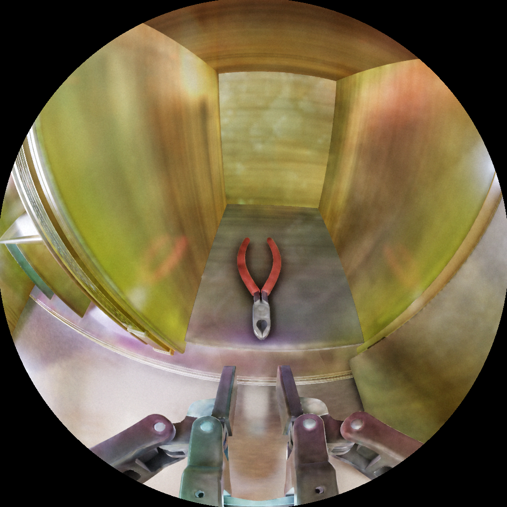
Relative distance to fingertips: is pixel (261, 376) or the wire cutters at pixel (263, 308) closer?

pixel (261, 376)

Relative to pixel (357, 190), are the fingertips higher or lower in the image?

lower

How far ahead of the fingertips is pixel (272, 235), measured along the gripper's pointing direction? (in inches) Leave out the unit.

6.2

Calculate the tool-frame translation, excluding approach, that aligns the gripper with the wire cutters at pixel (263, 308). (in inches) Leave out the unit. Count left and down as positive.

[-0.3, -0.8]

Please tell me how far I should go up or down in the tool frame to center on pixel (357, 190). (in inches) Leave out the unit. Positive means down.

-5.2

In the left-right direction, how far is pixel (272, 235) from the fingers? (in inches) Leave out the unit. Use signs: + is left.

-0.9

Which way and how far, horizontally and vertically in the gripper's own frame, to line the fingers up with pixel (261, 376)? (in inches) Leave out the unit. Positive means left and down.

[-0.2, 1.1]

